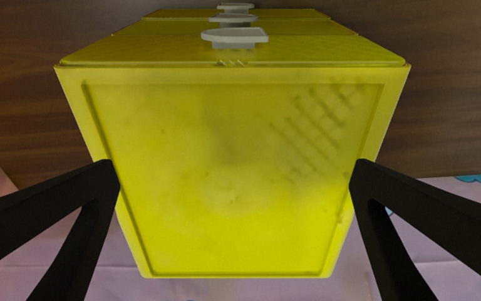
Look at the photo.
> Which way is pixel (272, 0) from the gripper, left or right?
right
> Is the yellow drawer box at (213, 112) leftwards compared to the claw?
yep
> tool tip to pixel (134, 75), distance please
8 cm
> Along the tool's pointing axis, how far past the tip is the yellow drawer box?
6 cm
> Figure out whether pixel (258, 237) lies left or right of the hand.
right
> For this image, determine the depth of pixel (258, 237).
21 cm
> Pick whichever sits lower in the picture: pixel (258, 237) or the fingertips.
pixel (258, 237)
